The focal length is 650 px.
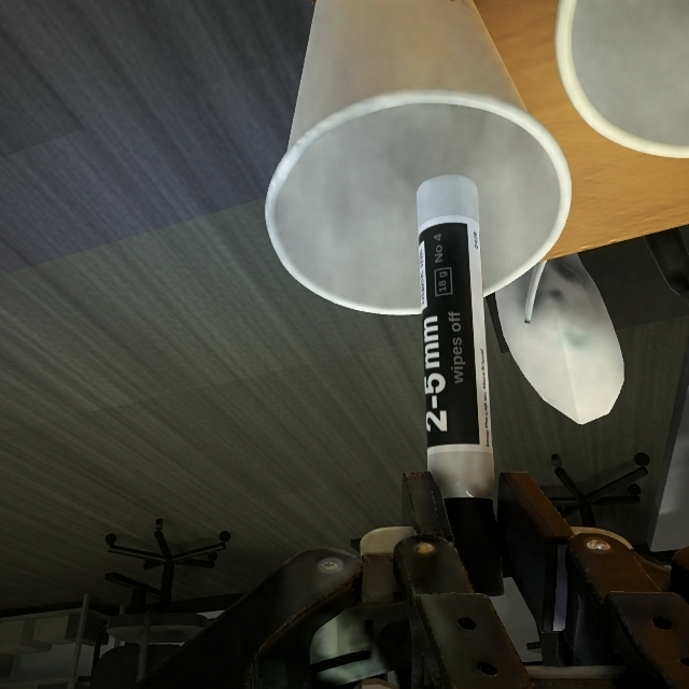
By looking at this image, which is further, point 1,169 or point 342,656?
point 1,169

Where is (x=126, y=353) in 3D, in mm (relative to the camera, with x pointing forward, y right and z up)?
(2001, -669, -28)

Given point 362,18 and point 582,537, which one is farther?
point 362,18

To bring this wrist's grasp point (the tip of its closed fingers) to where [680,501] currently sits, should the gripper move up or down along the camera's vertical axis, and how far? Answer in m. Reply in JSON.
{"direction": "down", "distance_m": 0.217}

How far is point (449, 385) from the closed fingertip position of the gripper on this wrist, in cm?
3.1

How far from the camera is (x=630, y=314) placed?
632 millimetres

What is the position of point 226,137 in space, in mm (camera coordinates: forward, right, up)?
(1345, -243, 428)

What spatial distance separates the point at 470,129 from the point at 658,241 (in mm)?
296

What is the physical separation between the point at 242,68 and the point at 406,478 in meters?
1.21

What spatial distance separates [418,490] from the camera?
0.508ft

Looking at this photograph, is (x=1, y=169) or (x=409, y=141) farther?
(x=1, y=169)

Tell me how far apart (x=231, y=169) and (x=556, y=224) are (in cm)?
130.6

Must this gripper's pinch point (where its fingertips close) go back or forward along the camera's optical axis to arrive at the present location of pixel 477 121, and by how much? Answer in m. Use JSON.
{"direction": "forward", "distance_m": 0.073}

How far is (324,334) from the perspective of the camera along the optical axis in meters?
1.95

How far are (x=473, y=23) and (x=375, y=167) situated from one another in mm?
69

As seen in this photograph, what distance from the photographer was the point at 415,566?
0.12 metres

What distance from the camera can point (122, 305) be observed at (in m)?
1.80

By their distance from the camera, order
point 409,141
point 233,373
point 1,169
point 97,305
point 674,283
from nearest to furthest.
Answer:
point 409,141
point 674,283
point 1,169
point 97,305
point 233,373

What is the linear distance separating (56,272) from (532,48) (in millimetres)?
1635

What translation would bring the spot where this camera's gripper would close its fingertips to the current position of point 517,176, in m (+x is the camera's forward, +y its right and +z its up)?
(0.047, 0.027, 0.098)

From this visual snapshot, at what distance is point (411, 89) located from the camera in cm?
15.6

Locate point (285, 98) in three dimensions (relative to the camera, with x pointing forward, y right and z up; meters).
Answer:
(1.273, -0.115, 0.481)

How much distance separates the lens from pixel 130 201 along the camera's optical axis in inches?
58.44

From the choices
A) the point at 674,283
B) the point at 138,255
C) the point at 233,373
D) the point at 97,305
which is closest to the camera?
the point at 674,283

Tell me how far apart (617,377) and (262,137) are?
1.05m

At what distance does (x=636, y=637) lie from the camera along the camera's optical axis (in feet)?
0.30

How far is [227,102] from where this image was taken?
50.28 inches
